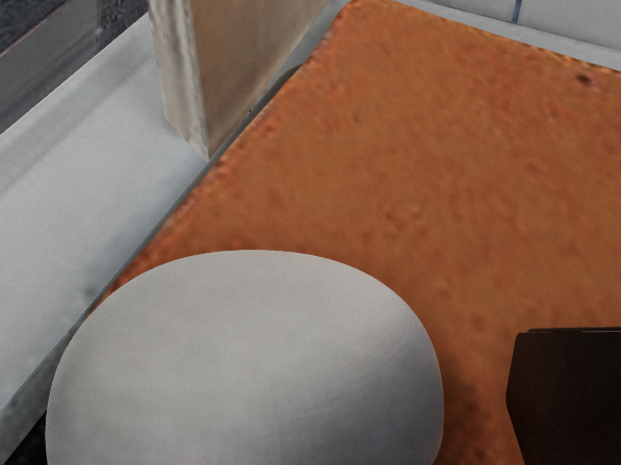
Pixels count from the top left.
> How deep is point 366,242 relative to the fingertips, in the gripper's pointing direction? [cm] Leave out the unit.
3.2
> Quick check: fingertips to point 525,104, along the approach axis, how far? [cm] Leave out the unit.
6.7
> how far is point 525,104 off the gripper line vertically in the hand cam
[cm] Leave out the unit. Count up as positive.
+0.4
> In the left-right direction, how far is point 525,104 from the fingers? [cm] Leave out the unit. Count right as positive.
+5.3
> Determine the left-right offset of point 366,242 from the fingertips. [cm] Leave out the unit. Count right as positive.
+1.9
